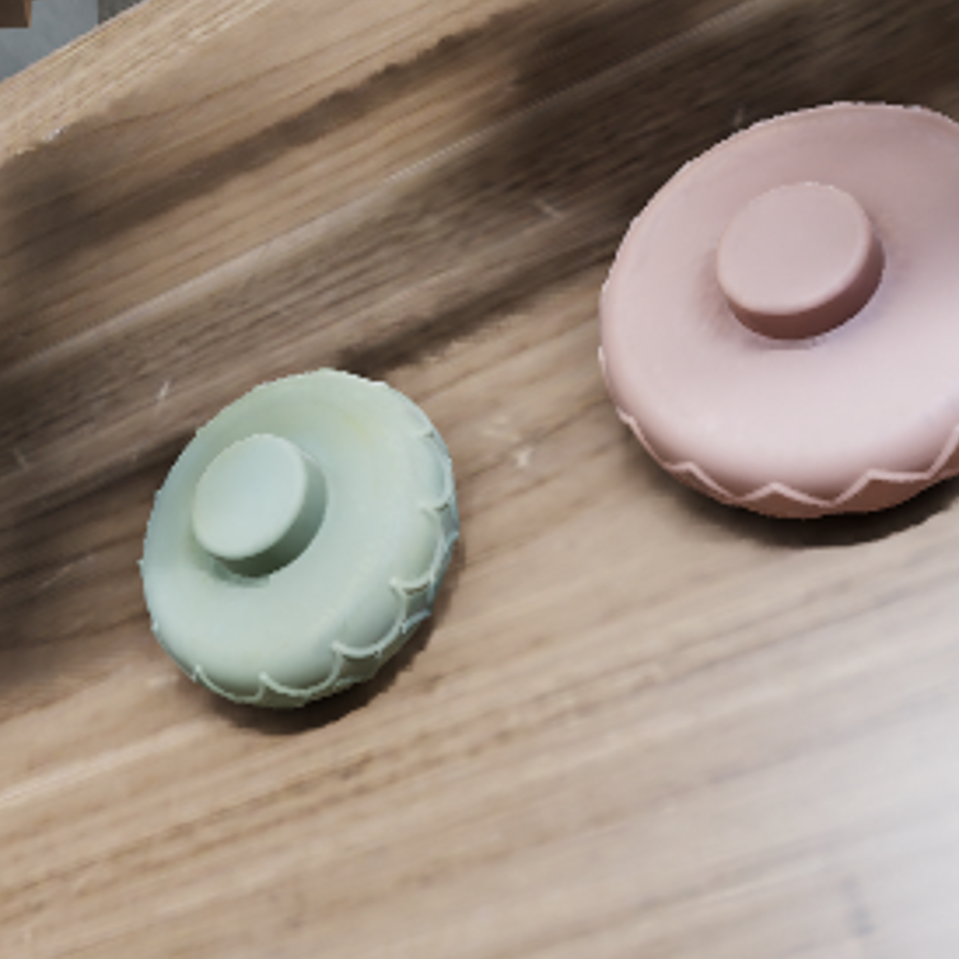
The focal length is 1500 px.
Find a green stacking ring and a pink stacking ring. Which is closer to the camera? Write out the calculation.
Green stacking ring: at (313, 593), depth ≈ 26.3 cm
Pink stacking ring: at (747, 316), depth ≈ 23.9 cm
Depths: 23.9 < 26.3
Closer: pink stacking ring
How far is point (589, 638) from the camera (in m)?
0.251
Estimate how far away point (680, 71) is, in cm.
30.2
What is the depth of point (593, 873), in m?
0.231
